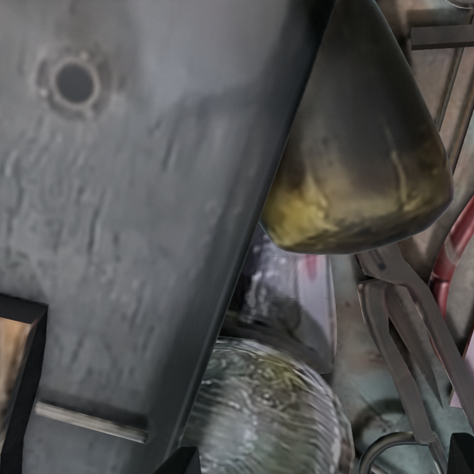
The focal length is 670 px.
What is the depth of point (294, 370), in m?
0.24
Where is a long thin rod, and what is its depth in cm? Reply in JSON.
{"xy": [455, 151], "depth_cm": 23.7}
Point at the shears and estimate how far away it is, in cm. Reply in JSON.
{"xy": [471, 403], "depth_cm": 25.4}
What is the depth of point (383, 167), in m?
0.18
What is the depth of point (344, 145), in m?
0.18
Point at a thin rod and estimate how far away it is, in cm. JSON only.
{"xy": [441, 118], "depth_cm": 23.4}
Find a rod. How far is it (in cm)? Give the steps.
Location: (126, 432)
Edges: (34, 407), (148, 438)
Size in pixels = √((148 - 34)² + (438 - 407)²) = 118 px
Physical size ≈ 2.9 cm
Distance from the camera = focal length · physical size / size in pixels = 670 · 2.9 / 118 = 16.5 cm
